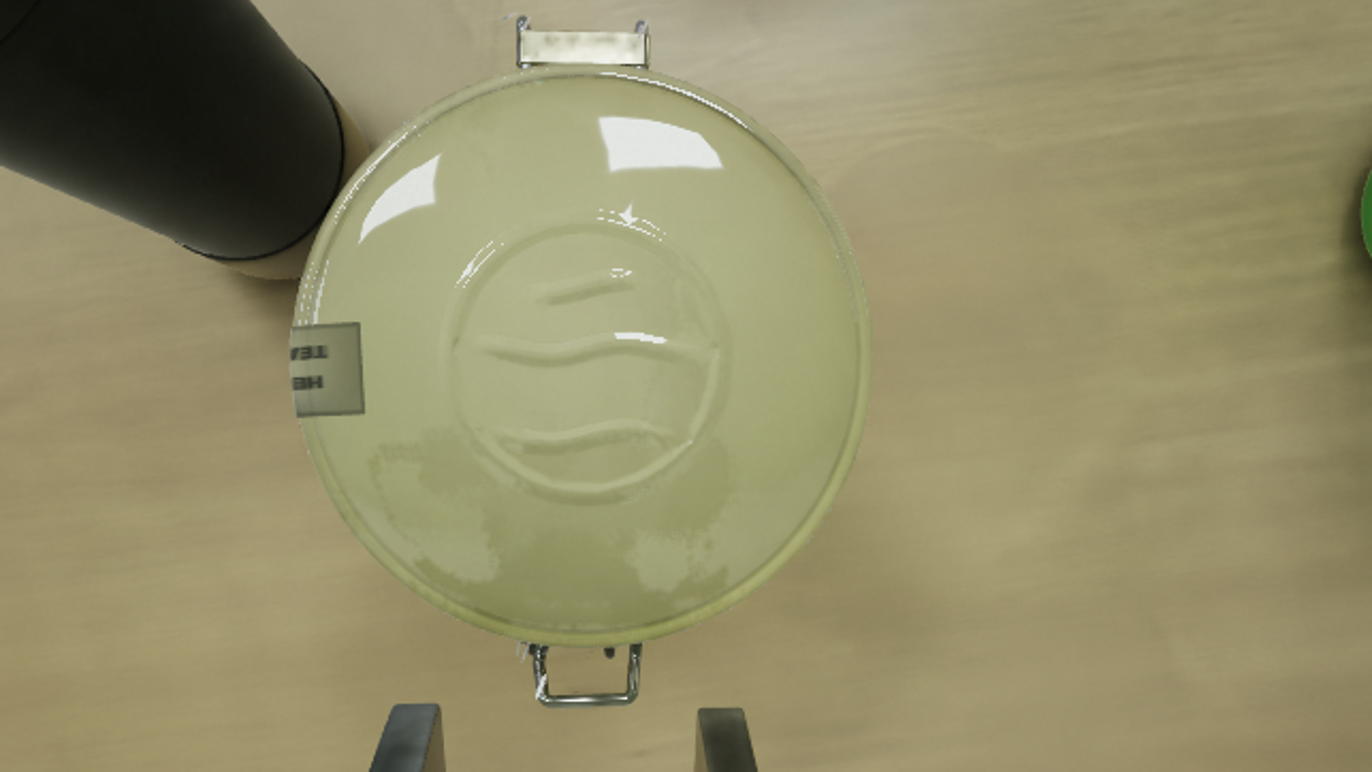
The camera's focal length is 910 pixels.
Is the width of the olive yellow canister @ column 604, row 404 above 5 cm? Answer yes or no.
yes

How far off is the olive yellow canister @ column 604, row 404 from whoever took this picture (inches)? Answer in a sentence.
Seen from the camera, the olive yellow canister @ column 604, row 404 lies at a depth of 5.5 in.

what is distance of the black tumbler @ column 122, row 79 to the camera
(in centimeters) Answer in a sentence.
From the lens, the black tumbler @ column 122, row 79 is about 15.8 cm away.

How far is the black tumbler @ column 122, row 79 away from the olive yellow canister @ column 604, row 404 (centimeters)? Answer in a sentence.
The direct distance between the black tumbler @ column 122, row 79 and the olive yellow canister @ column 604, row 404 works out to 10.4 cm.

